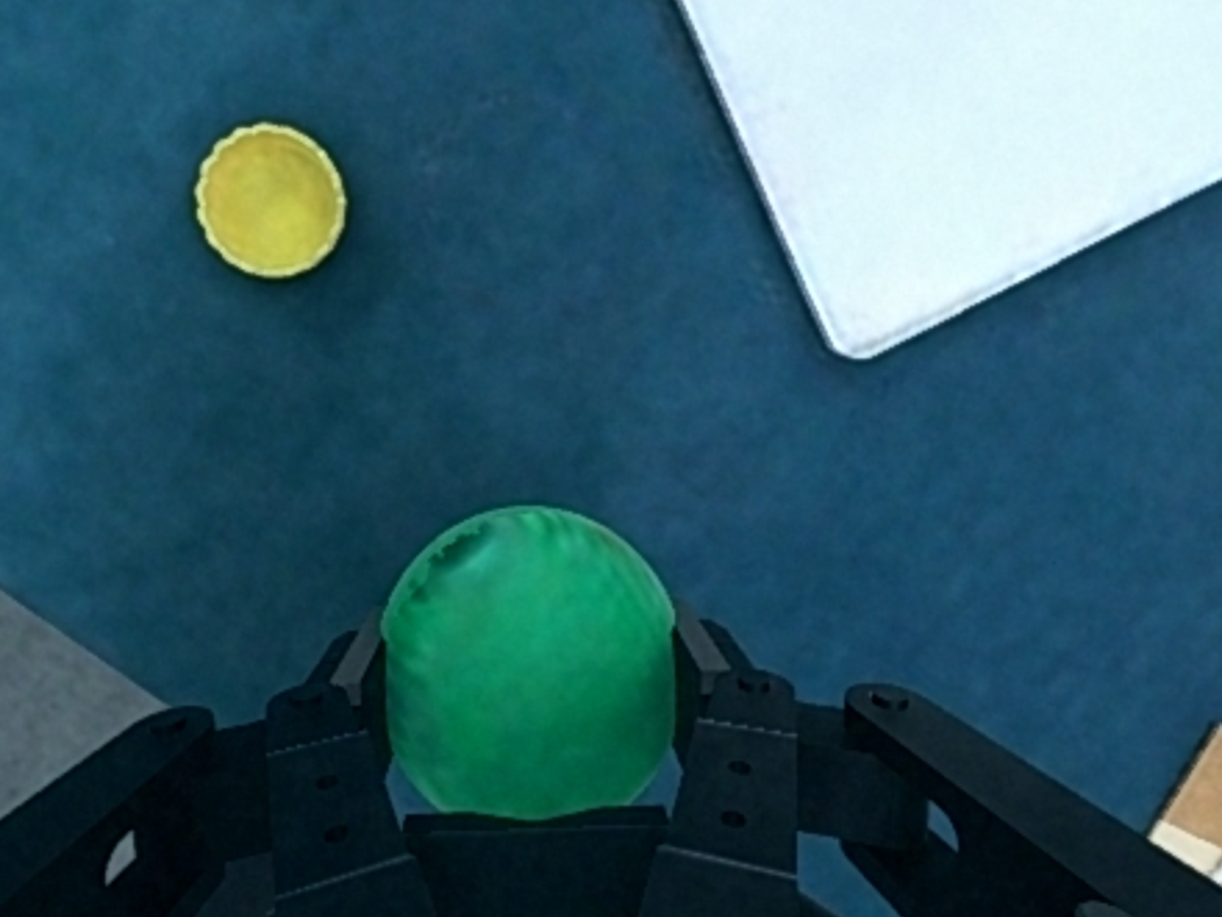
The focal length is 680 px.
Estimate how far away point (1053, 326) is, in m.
0.242
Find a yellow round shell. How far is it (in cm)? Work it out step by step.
Position in the image: (270, 170)
Edges: (270, 125), (270, 275)
Apparent size = 275 − 125 = 150 px
Physical size ≈ 4.7 cm
Distance = focal length × physical size / apparent size = 680 × 4.7 / 150 = 21.3 cm
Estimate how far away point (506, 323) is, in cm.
24.5
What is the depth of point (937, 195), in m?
0.230
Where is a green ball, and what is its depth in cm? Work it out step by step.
Position in the image: (579, 634)
Edges: (386, 662), (674, 662)
Apparent size = 674 − 386 = 288 px
Physical size ≈ 5.2 cm
Distance = focal length × physical size / apparent size = 680 × 5.2 / 288 = 12.3 cm
